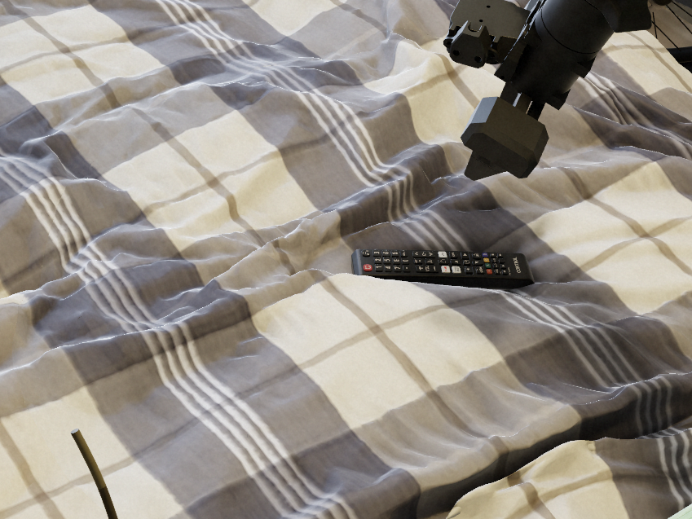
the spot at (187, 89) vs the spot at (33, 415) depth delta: 0.37 metres
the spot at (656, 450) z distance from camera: 1.25 metres
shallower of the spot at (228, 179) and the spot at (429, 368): the spot at (429, 368)
